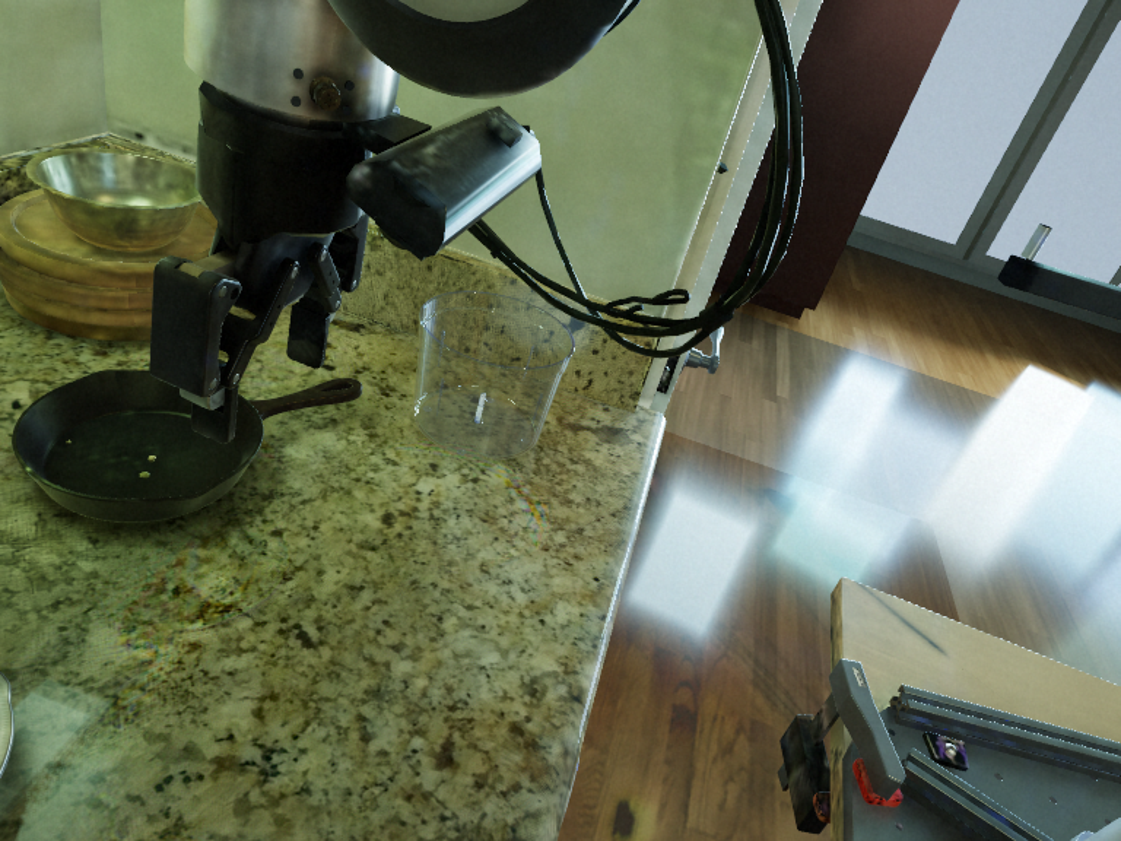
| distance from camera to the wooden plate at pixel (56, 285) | 64 cm |
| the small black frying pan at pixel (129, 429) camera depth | 60 cm |
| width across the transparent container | 12 cm |
